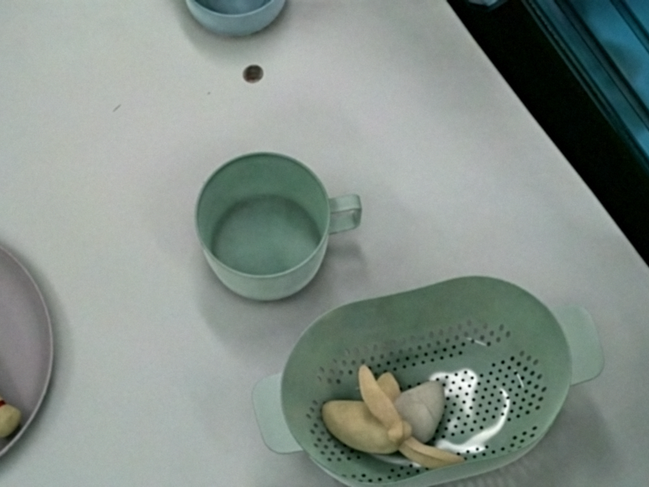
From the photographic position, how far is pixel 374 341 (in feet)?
8.221

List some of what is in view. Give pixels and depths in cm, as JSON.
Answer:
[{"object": "green strainer", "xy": [286, 427], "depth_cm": 239.6}, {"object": "green cup", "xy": [277, 232], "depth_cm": 256.8}]

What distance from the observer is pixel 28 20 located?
266.2cm

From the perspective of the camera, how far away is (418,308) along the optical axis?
8.138 ft

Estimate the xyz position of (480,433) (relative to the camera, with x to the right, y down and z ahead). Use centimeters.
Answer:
(14.3, 17.3, 248.9)

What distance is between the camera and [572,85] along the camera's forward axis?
107.02 inches

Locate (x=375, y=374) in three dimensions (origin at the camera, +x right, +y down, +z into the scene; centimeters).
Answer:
(4.7, 12.1, 251.8)

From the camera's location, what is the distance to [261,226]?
2.571 meters

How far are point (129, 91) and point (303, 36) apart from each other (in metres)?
0.178

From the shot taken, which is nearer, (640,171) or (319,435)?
(319,435)

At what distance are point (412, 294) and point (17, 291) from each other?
15.01 inches

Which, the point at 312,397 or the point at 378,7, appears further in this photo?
the point at 378,7

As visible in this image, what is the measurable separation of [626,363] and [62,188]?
0.559 meters

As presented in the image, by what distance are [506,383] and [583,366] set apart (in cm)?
11.4

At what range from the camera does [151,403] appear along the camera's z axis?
2513 millimetres

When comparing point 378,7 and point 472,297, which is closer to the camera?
point 472,297

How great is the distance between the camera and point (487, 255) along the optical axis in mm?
2559

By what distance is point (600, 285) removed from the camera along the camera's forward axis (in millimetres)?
2545
